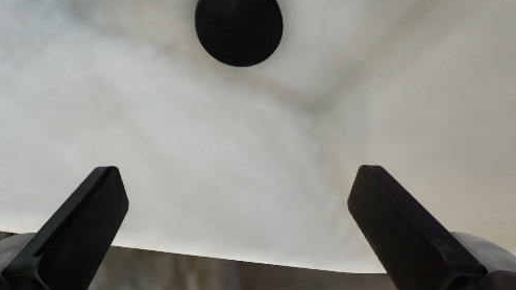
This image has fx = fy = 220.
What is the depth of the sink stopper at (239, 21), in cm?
17.7
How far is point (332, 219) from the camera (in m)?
0.190
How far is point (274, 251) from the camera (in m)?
0.156
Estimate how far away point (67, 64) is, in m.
0.162
